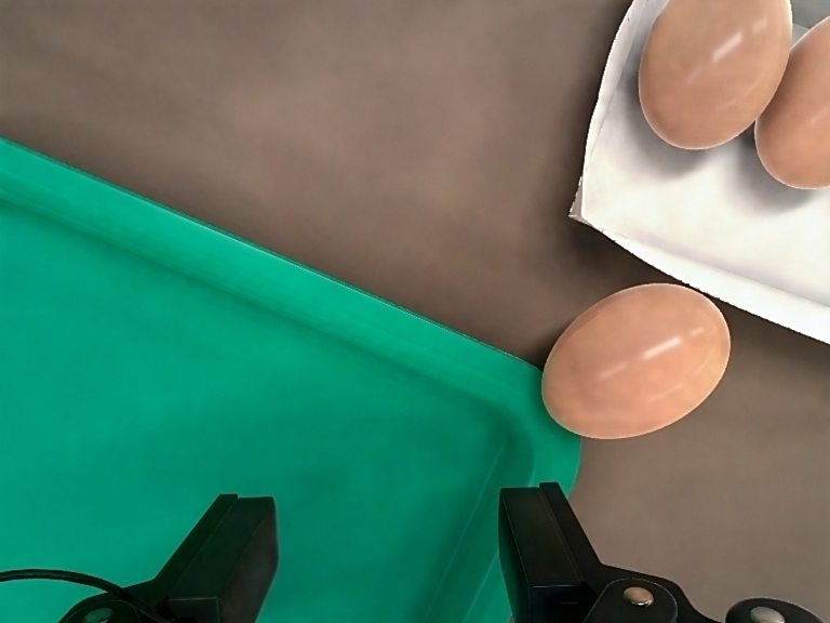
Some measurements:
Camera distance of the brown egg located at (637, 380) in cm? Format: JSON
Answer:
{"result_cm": 17.2}
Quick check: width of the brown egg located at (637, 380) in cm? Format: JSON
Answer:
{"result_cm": 5.7}
